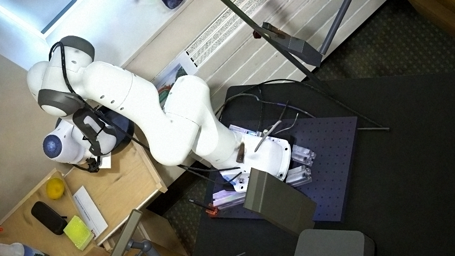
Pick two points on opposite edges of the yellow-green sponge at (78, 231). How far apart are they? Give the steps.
Physical size ~ 7.1 cm
Edge pixels: (70, 239), (86, 226)
Size in pixels = sqrt((86 - 70)**2 + (239 - 226)**2) = 21 px
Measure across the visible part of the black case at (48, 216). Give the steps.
Physical size ~ 5.9 cm
Edge pixels: (44, 225), (53, 210)
Size in pixels = sqrt((53 - 44)**2 + (225 - 210)**2) = 17 px
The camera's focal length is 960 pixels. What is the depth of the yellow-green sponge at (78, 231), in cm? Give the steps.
Depth = focal length * physical size / size in pixels = 960 * 7.1 / 21 = 324.6 cm
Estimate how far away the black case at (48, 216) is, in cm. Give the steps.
Depth = focal length * physical size / size in pixels = 960 * 5.9 / 17 = 333.2 cm
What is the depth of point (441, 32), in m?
3.601
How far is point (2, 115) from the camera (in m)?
3.285
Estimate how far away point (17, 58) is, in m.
3.224
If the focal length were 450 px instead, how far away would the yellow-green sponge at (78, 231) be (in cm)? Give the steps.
Depth = focal length * physical size / size in pixels = 450 * 7.1 / 21 = 152.1 cm
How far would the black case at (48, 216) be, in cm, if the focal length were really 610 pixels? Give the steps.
Depth = focal length * physical size / size in pixels = 610 * 5.9 / 17 = 211.7 cm
